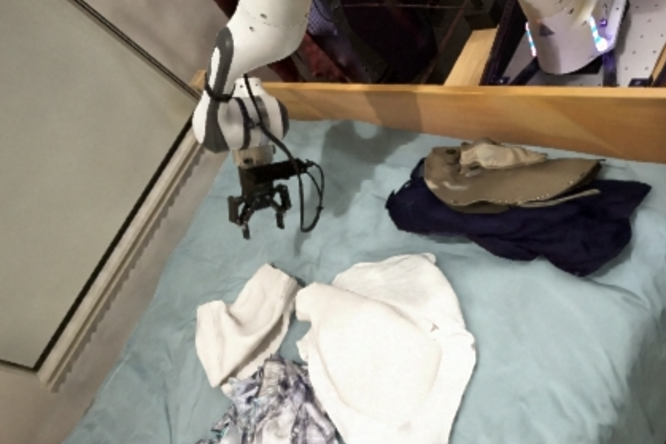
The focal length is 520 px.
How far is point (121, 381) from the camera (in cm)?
152.6
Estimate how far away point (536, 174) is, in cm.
95.2
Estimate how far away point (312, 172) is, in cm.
141.7
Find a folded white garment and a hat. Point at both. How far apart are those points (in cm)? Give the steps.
Folded white garment: pixel (263, 330), depth ≈ 120.1 cm
Hat: pixel (501, 174), depth ≈ 98.5 cm
Gap across the image ≈ 60.0 cm
Depth gap = 120.1 - 98.5 = 21.6 cm
Straight-line distance = sqrt(gap across the image^2 + depth gap^2) = sqrt(60.0^2 + 21.6^2) = 63.8 cm
